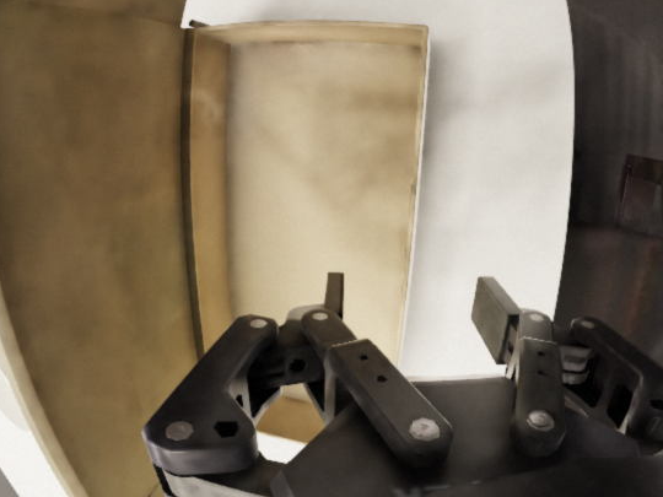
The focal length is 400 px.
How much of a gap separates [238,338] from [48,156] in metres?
0.099

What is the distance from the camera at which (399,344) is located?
20.1cm

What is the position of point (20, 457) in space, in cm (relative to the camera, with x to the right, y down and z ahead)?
(-67.4, 45.6, 58.5)

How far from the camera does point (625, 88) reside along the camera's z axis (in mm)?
722

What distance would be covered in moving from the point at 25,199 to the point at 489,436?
15.7 cm

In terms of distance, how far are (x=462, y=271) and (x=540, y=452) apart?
0.563 ft

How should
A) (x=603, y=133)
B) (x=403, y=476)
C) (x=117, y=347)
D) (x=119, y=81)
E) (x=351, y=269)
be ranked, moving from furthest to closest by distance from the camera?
1. (x=603, y=133)
2. (x=351, y=269)
3. (x=117, y=347)
4. (x=119, y=81)
5. (x=403, y=476)

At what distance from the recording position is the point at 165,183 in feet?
0.630

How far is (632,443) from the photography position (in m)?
0.064

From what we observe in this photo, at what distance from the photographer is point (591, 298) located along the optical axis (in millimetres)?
405

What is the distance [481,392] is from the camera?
0.293 ft

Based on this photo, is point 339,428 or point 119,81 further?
point 119,81

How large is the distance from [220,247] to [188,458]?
0.636ft

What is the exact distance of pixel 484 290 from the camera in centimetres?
15.3

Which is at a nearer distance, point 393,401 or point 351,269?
point 393,401

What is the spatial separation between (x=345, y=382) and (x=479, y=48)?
189mm

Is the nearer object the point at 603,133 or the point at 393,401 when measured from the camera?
the point at 393,401

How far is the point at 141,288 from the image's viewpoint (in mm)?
184

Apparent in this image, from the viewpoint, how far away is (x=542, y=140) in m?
0.194

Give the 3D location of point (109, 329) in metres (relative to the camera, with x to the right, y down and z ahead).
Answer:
(-0.103, 0.038, 0.162)

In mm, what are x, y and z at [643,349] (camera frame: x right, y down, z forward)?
(418, 142, 404)

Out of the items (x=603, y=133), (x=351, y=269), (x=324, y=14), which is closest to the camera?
(x=324, y=14)

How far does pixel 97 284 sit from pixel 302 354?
0.102m
